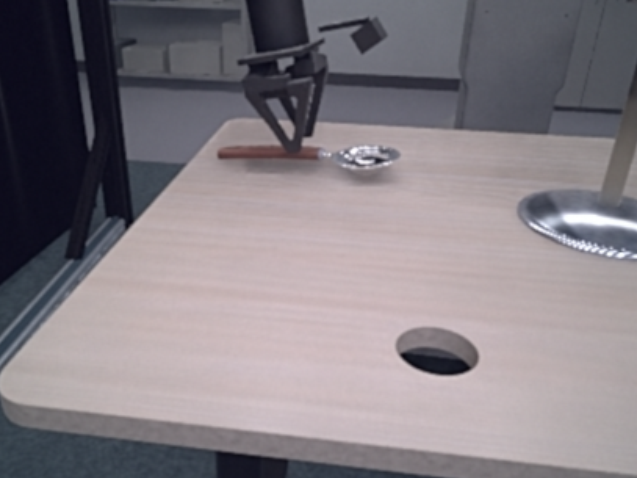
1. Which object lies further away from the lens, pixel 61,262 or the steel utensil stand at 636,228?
pixel 61,262
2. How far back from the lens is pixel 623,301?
0.429 m
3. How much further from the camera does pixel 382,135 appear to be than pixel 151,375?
0.454 m
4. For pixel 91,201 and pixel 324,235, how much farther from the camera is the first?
1.194 m
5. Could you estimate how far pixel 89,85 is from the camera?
1.735 m
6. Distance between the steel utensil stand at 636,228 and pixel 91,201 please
1.512 m
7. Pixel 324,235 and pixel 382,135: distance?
0.320 m
